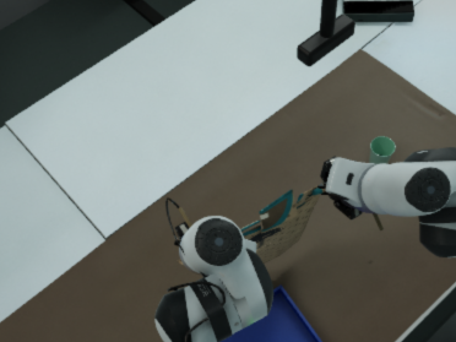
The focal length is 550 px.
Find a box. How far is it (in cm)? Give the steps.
Position in the image: (390, 6)
Endpoints: (342, 3), (412, 3)
Size in the image = 412 - 342 = 70 px
True size ≈ 26.2 cm
Depth = focal length × true size / size in the image = 550 × 26.2 / 70 = 205.9 cm
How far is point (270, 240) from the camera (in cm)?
132.8
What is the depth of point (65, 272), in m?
1.667
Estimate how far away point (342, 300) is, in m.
1.577
